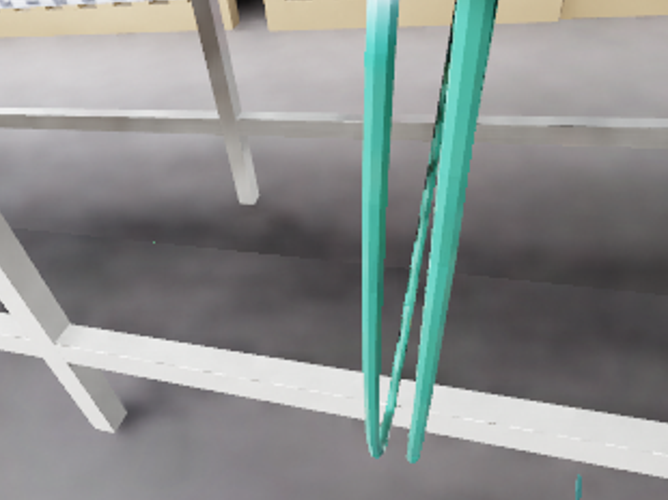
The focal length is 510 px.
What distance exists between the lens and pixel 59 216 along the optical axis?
1345mm

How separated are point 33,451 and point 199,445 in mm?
286

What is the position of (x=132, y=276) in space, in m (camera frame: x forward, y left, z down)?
(1.126, 0.471, 0.077)

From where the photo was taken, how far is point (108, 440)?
2.628 feet

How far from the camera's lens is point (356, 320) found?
98.0 centimetres

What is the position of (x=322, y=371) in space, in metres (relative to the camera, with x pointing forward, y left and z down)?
(0.603, 0.022, 0.155)

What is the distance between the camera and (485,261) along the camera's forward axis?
1085 millimetres

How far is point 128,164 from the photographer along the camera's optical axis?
1.538m

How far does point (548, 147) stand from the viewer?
141.6 cm

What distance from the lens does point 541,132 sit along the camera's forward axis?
1035 millimetres

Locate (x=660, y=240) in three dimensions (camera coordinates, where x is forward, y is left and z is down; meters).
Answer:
(1.100, -0.646, -0.001)

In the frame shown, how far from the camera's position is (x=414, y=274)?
173mm

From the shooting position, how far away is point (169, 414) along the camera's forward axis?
0.835 m
